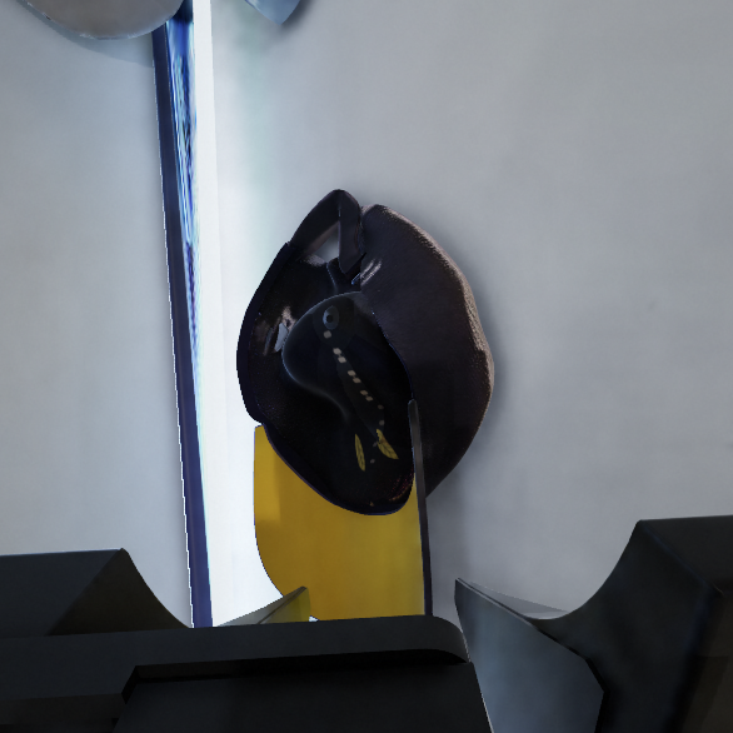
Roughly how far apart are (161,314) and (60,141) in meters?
0.166

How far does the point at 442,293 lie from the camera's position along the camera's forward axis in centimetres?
17.4

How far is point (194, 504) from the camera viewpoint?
0.330 meters

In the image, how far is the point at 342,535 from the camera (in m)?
0.233

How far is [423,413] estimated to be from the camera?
0.159m

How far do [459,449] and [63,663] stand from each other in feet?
0.527

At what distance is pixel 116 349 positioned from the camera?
315mm

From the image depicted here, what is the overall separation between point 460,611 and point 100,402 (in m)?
0.308

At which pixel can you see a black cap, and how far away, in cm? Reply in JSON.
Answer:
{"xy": [372, 380], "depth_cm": 20.8}

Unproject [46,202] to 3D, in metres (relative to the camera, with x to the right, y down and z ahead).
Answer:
(-0.264, -0.136, 0.299)

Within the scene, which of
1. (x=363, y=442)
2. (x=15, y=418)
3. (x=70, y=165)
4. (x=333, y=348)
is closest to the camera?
(x=333, y=348)

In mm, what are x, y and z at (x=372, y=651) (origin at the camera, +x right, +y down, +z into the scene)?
(0, 24, 32)

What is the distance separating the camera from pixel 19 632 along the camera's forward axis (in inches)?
1.42

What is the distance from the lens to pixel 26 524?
10.00 inches

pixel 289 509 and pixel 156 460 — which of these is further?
pixel 156 460

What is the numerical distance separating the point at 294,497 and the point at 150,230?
11.66 inches

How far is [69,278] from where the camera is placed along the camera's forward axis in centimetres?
30.0

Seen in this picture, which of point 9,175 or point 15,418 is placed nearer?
point 15,418
